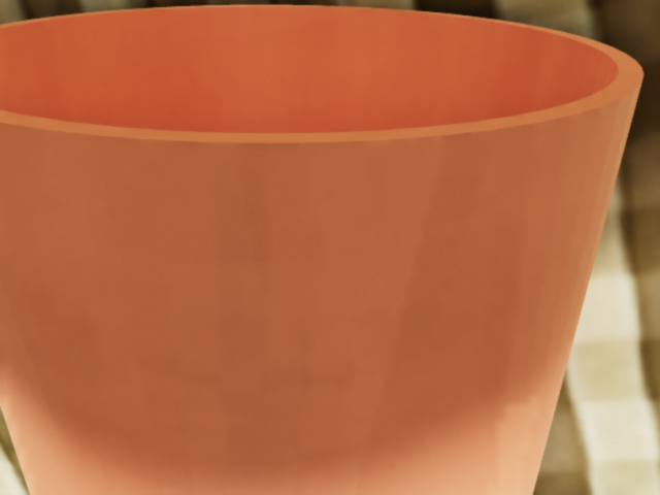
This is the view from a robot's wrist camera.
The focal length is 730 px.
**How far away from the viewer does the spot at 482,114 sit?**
around 90 millimetres

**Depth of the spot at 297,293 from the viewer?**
around 45 millimetres

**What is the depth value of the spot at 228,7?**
around 97 millimetres

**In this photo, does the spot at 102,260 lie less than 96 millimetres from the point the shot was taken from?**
yes

